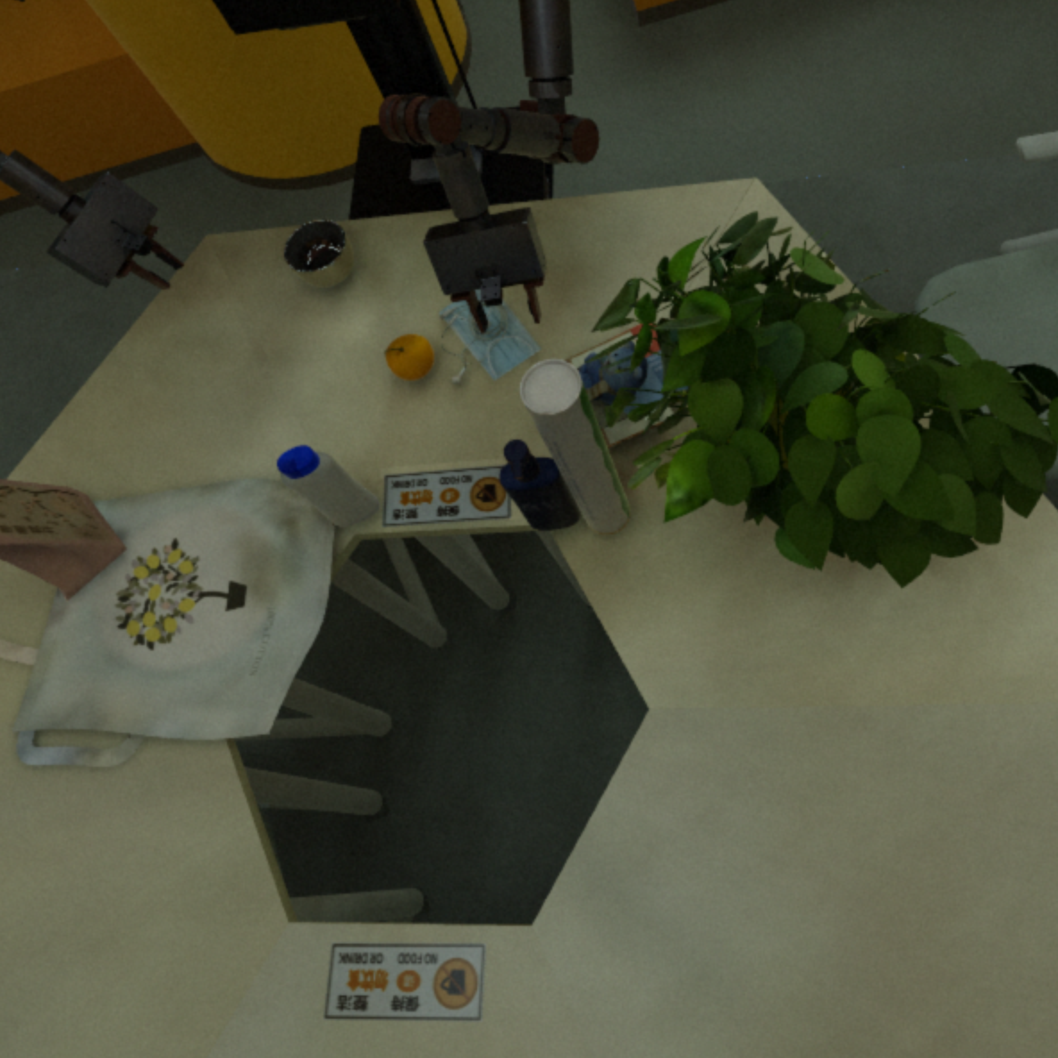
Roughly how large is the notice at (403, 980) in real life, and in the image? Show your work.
Physical span: about 20.1 cm
Edges: (327, 980), (484, 982)
Span in pixels = sqrt((484 - 327)^2 + (982 - 980)^2) = 157 px
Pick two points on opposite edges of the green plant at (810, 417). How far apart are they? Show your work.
Physical span: about 53.1 cm
Edges: (616, 296), (1000, 535)
Span in pixels = sqrt((1000 - 616)^2 + (535 - 296)^2) = 452 px
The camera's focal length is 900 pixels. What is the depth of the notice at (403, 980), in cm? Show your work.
Distance from the camera = focal length * physical span / span in pixels = 900 * 20.1 / 157 = 115.2 cm
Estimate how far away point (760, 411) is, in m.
0.96
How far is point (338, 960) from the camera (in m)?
1.12
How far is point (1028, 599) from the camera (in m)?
1.17
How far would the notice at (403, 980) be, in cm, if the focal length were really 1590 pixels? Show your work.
Distance from the camera = focal length * physical span / span in pixels = 1590 * 20.1 / 157 = 203.6 cm
